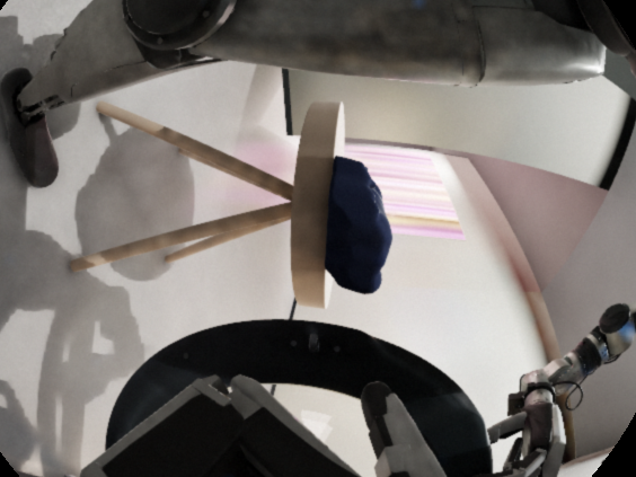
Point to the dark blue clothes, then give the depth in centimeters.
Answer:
(364, 244), 23.3 centimeters

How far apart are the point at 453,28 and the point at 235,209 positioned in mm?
1054

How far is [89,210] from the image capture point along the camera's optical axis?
362 millimetres

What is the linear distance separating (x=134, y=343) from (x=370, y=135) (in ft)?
5.64

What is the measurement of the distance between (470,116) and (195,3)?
6.102 feet

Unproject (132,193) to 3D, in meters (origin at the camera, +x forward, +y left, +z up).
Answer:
(0.480, 0.422, 0.101)

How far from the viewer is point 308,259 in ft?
0.94

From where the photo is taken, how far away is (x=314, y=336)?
22.1 cm

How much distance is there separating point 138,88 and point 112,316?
521mm

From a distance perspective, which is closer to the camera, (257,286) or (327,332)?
(327,332)

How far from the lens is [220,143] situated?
2.824ft

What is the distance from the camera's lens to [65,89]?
134 millimetres

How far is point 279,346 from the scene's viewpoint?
9.38 inches

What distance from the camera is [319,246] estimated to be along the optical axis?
27.6cm

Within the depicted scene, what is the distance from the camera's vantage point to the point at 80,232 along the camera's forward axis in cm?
34.4

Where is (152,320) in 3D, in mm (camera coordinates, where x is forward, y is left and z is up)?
(578, 442, -226)

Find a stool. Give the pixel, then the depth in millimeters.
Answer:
(301, 213), 269 millimeters

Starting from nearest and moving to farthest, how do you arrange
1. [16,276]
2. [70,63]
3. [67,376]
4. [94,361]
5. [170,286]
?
[70,63] < [16,276] < [67,376] < [94,361] < [170,286]

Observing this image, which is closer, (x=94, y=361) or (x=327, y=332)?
(x=327, y=332)
